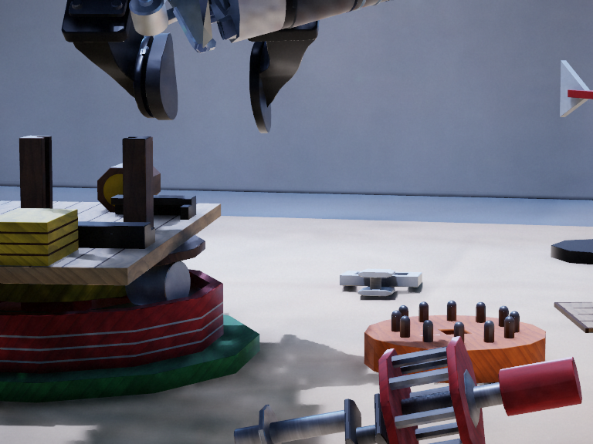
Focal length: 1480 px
Depth estimate for the surface at [394, 367], please.
=> 47.4 cm
Which lies at the greater depth: the crankshaft at pixel [418, 409] or the weather vane at pixel [575, 97]?
=> The weather vane
For my depth test, please say which of the wooden platform at pixel [94, 230] and the inner sails at pixel [581, 310] is the farther object.
=> The inner sails
Judging from the image, how far is the surface at [534, 218] from the inner sails at pixel [581, 310]?
=> 41.5 cm
Would you say the surface at [317, 18] or the surface at [534, 218] is farther from the camera?
=> The surface at [534, 218]
Work out how far the surface at [106, 52] is from the camera's viewpoint.
=> 63.2 cm
